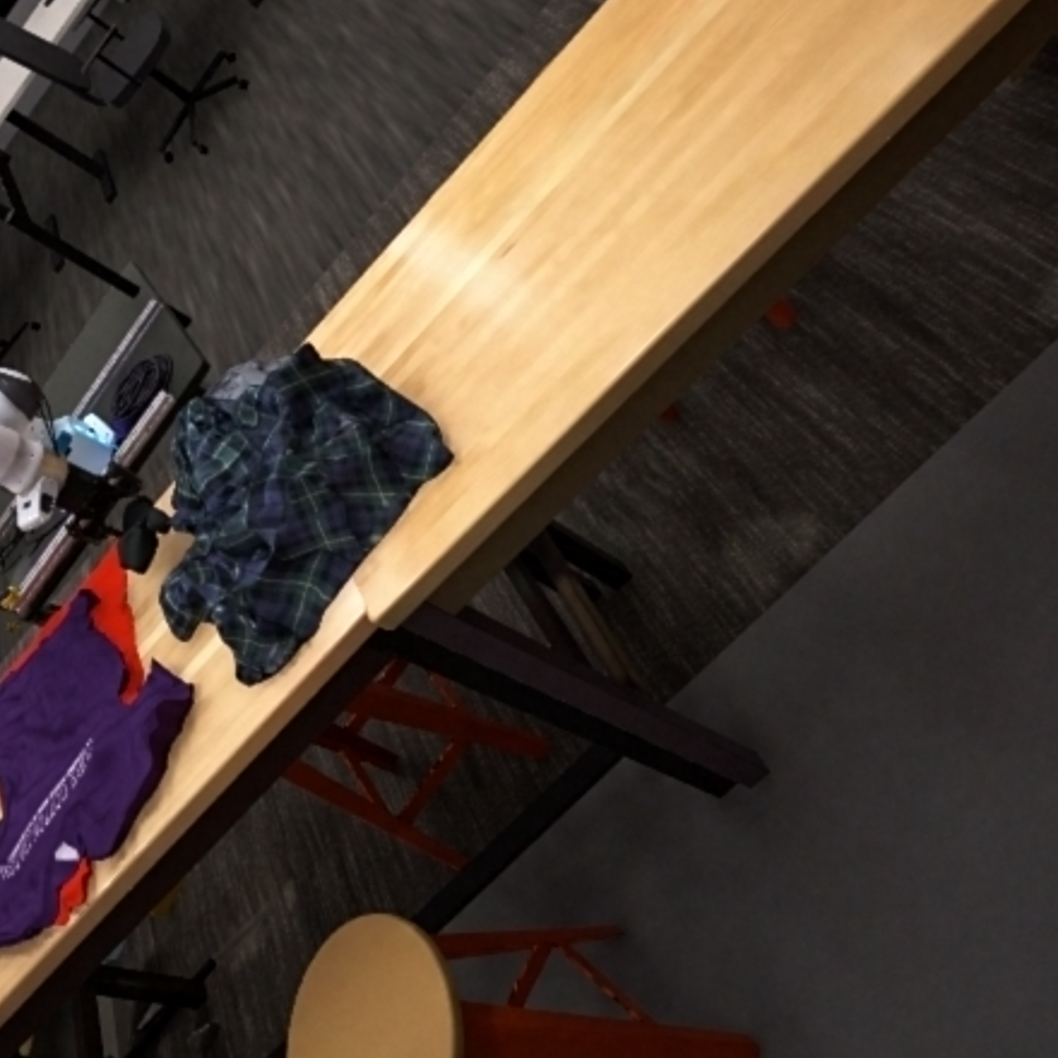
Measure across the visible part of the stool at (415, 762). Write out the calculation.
Actual span ~ 31.3 cm
Opposite edges: (377, 827), (456, 694)
Span in pixels = sqrt((456 - 377)**2 + (827 - 694)**2) = 155 px
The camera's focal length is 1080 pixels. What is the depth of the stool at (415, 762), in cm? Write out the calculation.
Depth = focal length * actual span / span in pixels = 1080 * 31.3 / 155 = 218.1 cm
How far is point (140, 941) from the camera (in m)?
3.054
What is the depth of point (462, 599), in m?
1.455
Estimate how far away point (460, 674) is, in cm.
157.8
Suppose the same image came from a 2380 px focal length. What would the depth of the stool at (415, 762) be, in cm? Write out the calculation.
Depth = focal length * actual span / span in pixels = 2380 * 31.3 / 155 = 480.6 cm
